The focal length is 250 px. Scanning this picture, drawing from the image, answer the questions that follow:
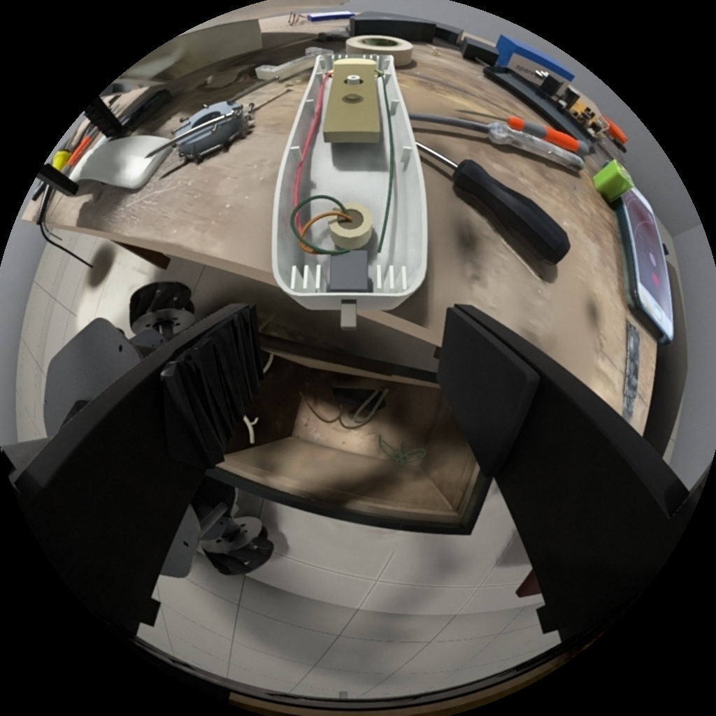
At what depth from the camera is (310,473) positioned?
381 millimetres

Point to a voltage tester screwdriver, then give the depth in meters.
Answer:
(525,142), 0.098 meters

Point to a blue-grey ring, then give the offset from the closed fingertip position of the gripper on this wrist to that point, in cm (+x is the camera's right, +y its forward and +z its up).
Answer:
(231, 118), offset (-7.6, 1.0, 14.3)

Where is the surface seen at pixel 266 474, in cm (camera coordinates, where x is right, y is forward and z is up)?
(-13.1, 32.3, -16.7)

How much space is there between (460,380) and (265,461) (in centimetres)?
38.9

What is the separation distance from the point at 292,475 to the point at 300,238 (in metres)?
0.358

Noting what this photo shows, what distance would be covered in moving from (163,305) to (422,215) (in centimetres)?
59.3

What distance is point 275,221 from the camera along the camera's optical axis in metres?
0.069

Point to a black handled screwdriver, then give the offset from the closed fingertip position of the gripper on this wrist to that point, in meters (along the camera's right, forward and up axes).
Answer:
(519, 216), offset (0.076, 0.003, 0.059)

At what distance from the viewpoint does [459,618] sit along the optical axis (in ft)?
1.854

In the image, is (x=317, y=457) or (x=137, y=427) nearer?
(x=137, y=427)

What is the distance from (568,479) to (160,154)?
250mm

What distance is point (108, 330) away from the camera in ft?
0.958

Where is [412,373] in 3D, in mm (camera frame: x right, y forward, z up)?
(65, 300, -19)

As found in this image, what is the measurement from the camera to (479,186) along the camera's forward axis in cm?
9.2

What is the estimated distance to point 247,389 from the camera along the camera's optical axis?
72mm

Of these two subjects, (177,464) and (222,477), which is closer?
(177,464)

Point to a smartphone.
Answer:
(639,298)

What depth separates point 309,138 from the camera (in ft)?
0.231

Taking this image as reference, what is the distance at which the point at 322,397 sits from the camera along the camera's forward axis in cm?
59.5
